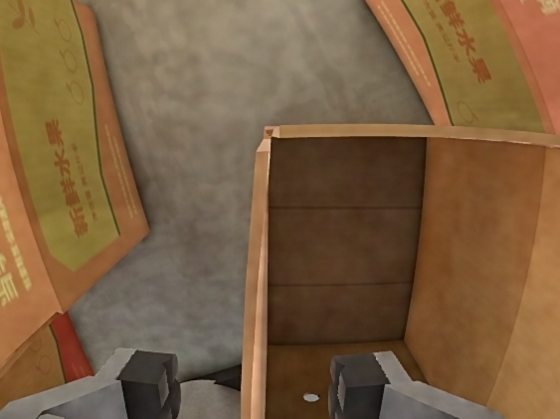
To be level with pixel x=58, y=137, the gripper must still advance 17cm.
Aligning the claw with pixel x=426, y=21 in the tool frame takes 13cm right and 18cm up.
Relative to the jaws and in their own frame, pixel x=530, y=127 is 18cm right, 8cm up and 13cm forward.
